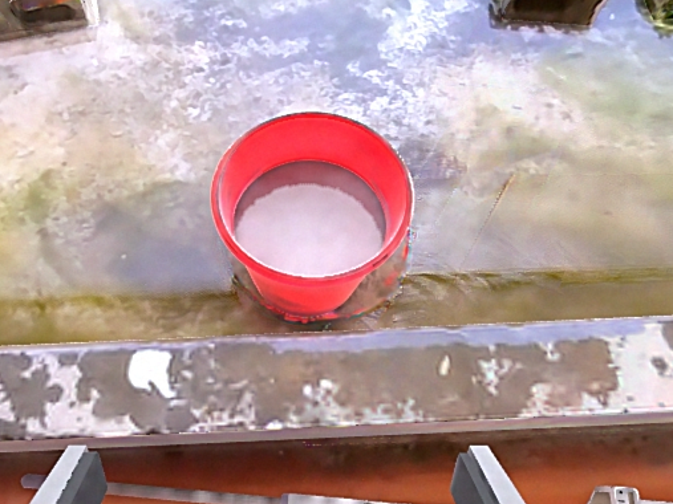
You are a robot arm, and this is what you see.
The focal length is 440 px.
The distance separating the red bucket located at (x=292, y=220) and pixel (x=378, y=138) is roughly 19 centimeters.
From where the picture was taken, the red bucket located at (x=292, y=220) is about 77 centimeters away.
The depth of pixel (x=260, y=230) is 75 centimeters.
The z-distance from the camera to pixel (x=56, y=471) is 8 centimeters.
